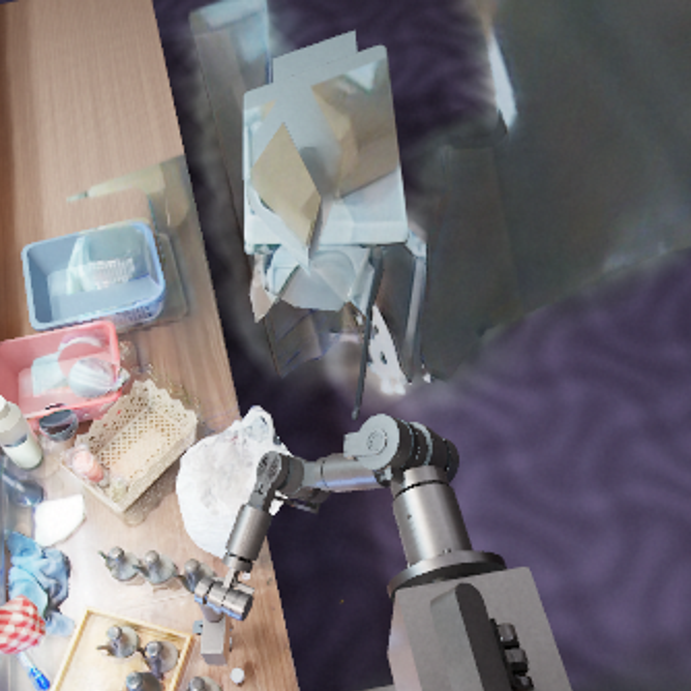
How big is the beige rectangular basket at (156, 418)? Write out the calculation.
Actual size ≈ 29.1 cm
Edge pixels: (89, 485), (175, 399)
Apparent size = √((175 − 89)² + (485 − 399)²) = 122 px
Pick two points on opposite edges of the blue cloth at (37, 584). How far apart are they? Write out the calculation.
Actual size ≈ 13.4 cm
Edge pixels: (8, 586), (70, 582)
Apparent size = √((70 − 8)² + (586 − 582)²) = 62 px
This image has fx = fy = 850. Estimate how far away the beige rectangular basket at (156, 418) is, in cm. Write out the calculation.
Distance from the camera = focal length × actual size / apparent size = 850 × 29.1 / 122 = 202.7 cm
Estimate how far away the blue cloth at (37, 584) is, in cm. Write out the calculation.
Distance from the camera = focal length × actual size / apparent size = 850 × 13.4 / 62 = 183.7 cm
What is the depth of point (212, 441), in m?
1.896
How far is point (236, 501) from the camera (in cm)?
181.6
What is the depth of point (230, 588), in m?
1.518
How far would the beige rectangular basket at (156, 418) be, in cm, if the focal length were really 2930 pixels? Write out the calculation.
Distance from the camera = focal length × actual size / apparent size = 2930 × 29.1 / 122 = 698.9 cm
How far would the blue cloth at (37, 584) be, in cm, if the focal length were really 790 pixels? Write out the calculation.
Distance from the camera = focal length × actual size / apparent size = 790 × 13.4 / 62 = 170.7 cm
